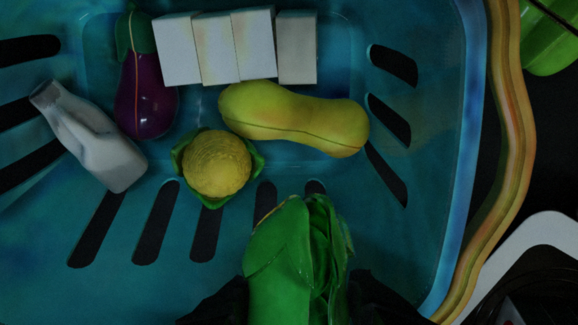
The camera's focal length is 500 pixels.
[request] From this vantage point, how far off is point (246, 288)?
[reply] 0.159 m
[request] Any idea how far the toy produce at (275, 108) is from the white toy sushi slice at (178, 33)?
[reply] 0.066 m
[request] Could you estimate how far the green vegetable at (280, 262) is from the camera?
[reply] 0.138 m
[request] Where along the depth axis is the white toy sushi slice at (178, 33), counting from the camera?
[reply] 0.269 m
